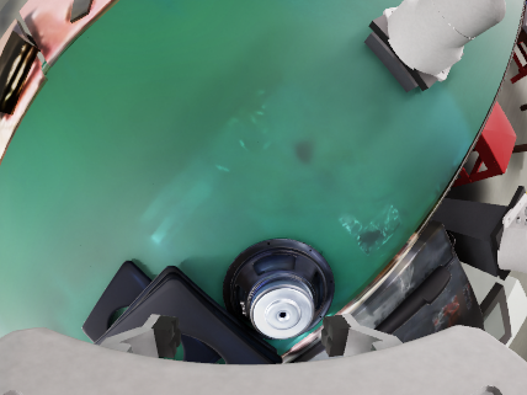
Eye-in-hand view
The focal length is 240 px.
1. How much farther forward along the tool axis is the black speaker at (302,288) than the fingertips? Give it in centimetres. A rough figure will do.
21 cm
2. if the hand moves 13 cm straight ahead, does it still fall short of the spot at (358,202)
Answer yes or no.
yes
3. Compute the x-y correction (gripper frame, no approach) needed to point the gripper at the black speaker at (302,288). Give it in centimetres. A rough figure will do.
8 cm to the right, 7 cm down
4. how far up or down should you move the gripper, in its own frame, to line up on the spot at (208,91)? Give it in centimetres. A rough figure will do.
26 cm up
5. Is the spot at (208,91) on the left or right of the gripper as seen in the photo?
left
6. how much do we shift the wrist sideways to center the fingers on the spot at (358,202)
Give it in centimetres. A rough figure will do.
20 cm to the right
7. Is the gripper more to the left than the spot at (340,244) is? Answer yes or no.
yes
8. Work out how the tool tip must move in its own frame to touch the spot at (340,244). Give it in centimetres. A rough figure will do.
17 cm to the right, 2 cm down, 29 cm forward
